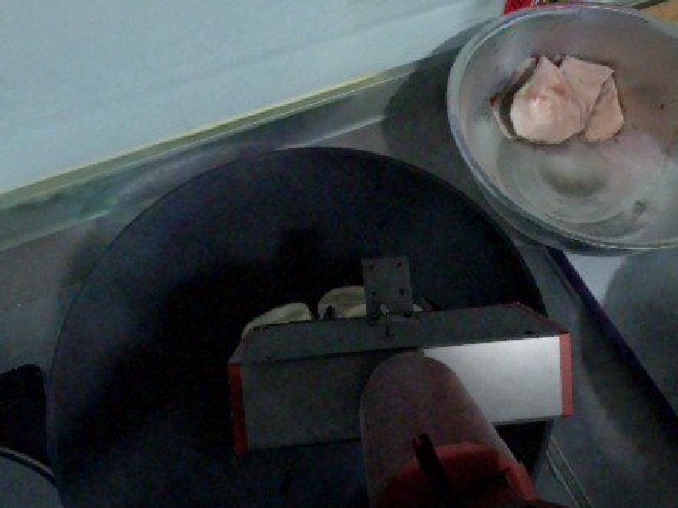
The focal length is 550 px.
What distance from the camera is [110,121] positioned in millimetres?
555

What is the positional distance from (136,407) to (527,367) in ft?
0.953

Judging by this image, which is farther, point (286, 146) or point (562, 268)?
point (286, 146)

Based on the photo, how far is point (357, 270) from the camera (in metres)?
0.487

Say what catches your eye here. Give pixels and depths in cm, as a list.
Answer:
- raw pink meat [611,117]: 59.9 cm
- meat chunk [530,117]: 57.9 cm
- steel bowl [602,205]: 56.4 cm

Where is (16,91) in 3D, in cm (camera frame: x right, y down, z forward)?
(-27.4, -14.0, 49.4)

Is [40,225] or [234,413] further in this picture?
[40,225]

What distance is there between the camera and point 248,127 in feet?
2.006

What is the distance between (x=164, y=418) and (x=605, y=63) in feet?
1.916

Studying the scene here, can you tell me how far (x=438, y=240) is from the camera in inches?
17.48

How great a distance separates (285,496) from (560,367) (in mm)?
253

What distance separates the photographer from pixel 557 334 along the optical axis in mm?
250

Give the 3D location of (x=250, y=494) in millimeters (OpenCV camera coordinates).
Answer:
(-64, 178, 414)

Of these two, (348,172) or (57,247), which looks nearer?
(348,172)

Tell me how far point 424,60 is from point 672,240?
0.351 meters

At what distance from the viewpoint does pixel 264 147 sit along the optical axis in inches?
25.43

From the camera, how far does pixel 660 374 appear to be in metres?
0.478

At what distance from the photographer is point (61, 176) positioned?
0.588m
